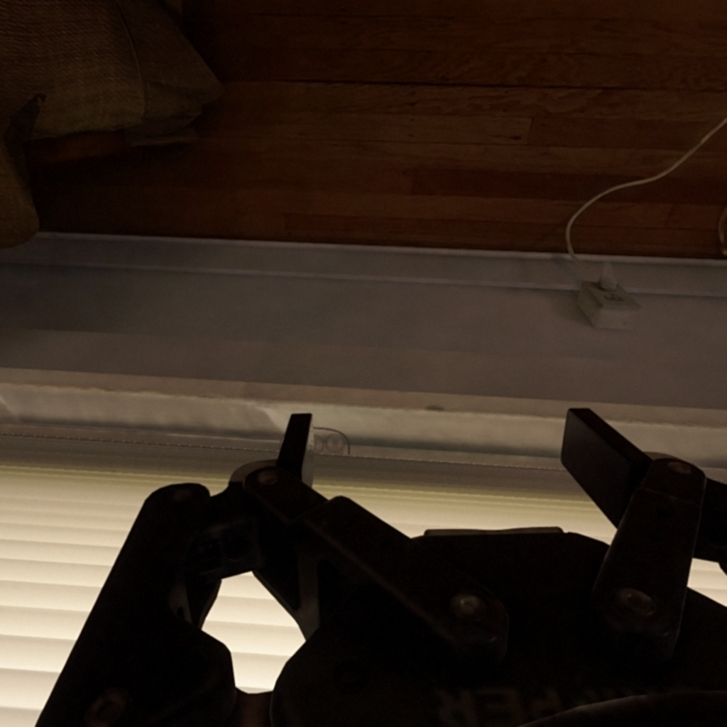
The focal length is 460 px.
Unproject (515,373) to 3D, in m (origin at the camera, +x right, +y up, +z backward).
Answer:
(0.160, -0.010, -0.485)

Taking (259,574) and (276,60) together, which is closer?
(259,574)

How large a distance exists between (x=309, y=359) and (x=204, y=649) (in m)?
0.44

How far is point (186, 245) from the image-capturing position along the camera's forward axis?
3.602 feet

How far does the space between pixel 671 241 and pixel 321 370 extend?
3.134ft

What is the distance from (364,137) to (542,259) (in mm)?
476

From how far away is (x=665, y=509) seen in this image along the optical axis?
9.1 cm

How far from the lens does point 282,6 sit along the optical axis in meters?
0.86

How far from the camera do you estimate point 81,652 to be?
6.7 cm

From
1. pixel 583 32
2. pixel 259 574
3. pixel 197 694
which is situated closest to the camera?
pixel 197 694

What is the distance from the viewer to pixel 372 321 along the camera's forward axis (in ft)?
2.65

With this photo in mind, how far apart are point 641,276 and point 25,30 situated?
1.07m

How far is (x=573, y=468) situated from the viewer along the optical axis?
15.2 cm

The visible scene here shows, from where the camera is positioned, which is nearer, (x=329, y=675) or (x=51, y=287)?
(x=329, y=675)

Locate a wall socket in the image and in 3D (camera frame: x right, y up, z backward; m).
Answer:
[603,314], at (0.405, 0.082, -0.780)

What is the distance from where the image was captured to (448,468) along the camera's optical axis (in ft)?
1.14

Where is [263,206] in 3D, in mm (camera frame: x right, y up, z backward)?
(-229, 360, -1064)

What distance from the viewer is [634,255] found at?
105.3cm
